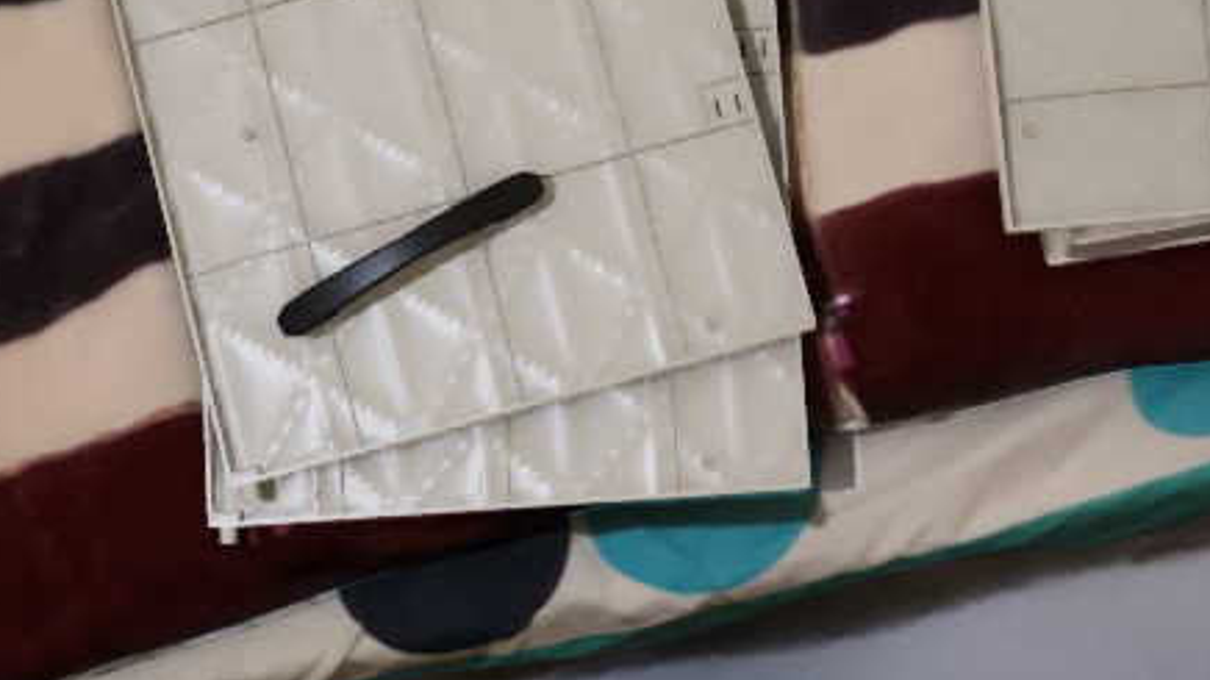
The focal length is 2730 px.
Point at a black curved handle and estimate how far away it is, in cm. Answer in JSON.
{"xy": [298, 317], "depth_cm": 109.2}
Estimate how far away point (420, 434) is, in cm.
108.9
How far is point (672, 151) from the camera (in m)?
1.109
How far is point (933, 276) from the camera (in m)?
1.114
